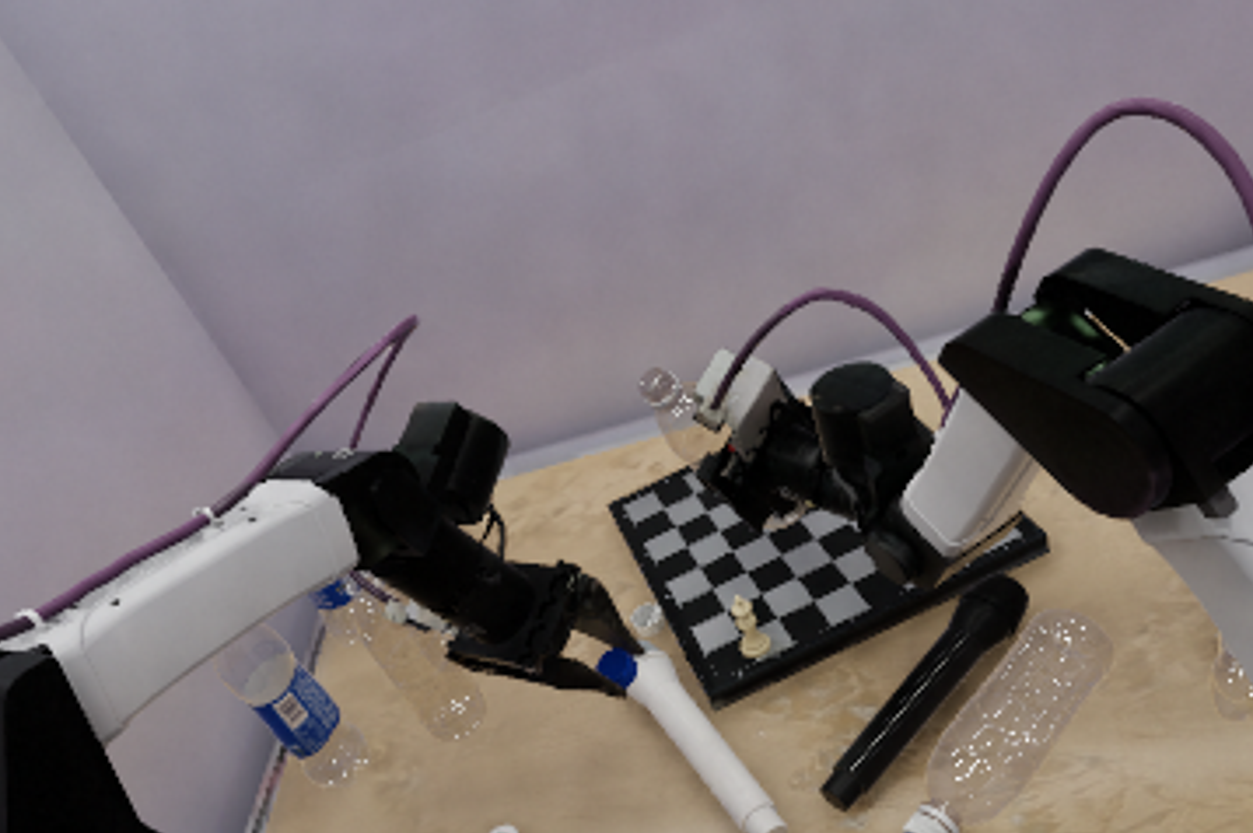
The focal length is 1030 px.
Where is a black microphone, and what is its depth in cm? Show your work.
Pixel: (932, 677)
Opposite edges: (821, 794), (1018, 582)
Size in the image = sqrt((1018 - 821)^2 + (794 - 582)^2) = 289 px
Real size ≈ 23.3 cm
Distance = focal length * real size / size in the image = 1030 * 23.3 / 289 = 83.0 cm
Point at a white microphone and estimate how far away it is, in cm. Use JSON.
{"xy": [666, 698], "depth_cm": 86.4}
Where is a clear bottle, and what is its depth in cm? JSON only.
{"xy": [320, 726], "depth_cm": 93.5}
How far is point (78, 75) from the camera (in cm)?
101.7
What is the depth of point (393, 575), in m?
0.64
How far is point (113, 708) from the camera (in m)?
0.46
